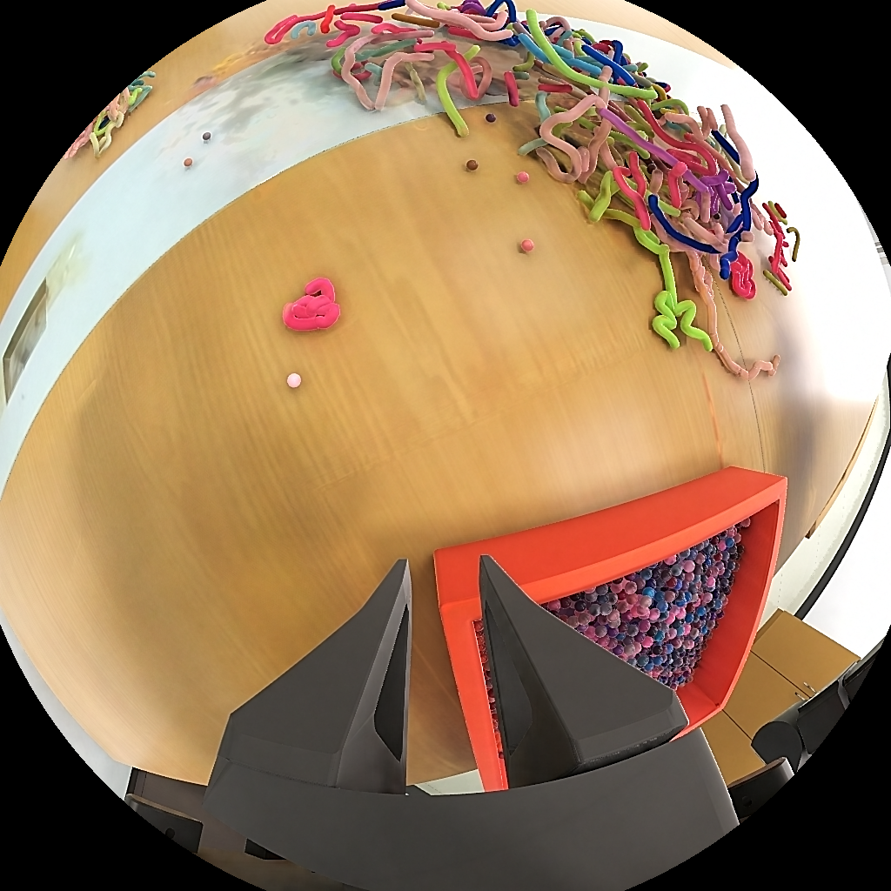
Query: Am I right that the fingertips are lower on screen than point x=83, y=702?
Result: No.
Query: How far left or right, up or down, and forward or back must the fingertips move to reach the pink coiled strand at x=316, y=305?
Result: Left 62 millimeters, then up 85 millimeters, then forward 88 millimeters.
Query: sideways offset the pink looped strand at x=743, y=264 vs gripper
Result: Right 250 millimeters.
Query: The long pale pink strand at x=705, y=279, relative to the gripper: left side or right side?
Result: Right.
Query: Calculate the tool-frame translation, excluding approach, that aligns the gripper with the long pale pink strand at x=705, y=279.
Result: Right 194 millimeters, then up 123 millimeters.
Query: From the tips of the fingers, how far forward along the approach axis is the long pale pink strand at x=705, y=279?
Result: 115 millimeters.
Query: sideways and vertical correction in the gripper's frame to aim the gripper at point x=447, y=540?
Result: Right 4 millimeters, then down 39 millimeters.
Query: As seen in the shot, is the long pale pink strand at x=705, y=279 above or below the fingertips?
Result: Above.
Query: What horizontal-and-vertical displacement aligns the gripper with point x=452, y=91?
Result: Right 11 millimeters, then up 259 millimeters.
